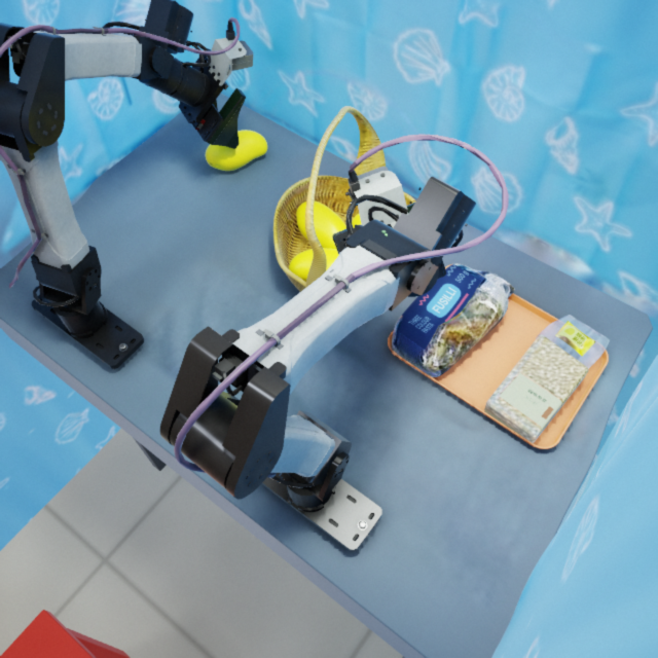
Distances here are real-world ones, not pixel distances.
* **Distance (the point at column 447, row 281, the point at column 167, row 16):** 58.4 cm
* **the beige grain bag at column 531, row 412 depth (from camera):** 95.9 cm
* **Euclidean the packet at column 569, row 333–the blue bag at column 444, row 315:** 19.1 cm
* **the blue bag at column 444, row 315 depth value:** 101.9 cm
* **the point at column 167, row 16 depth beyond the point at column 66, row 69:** 19.2 cm
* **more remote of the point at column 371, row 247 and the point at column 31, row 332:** the point at column 31, row 332
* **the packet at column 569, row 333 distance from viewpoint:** 102.5 cm
